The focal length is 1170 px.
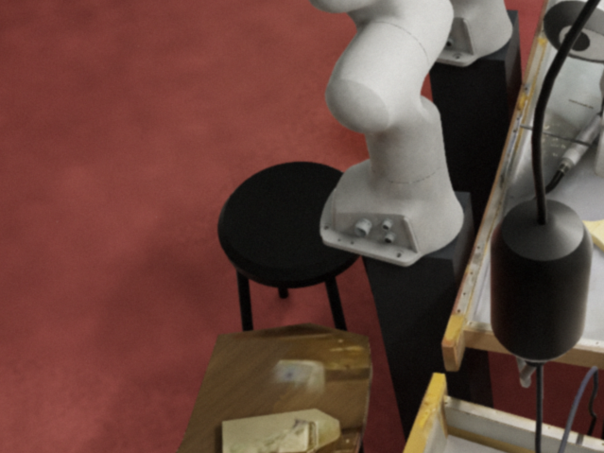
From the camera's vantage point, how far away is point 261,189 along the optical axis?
2354mm

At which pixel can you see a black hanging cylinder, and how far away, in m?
(546, 255), 0.946 m

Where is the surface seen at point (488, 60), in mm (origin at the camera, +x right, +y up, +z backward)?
(328, 291, -2045)

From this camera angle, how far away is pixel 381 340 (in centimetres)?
262.5

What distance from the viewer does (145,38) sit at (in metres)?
3.43

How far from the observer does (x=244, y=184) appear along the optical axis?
2368 millimetres

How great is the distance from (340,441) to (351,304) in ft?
2.74

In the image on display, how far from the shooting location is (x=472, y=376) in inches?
79.21

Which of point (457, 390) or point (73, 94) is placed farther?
point (73, 94)

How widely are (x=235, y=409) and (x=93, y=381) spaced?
0.78 metres

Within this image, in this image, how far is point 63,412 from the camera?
102.58 inches

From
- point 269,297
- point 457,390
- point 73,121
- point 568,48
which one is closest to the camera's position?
point 568,48

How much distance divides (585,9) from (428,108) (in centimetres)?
82.3

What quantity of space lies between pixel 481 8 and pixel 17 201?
4.997 ft

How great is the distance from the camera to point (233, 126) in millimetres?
3142

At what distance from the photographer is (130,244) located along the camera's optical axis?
2.91 m

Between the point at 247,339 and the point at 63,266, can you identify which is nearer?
the point at 247,339

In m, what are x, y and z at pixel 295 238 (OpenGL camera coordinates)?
(-0.013, -0.024, -2.257)
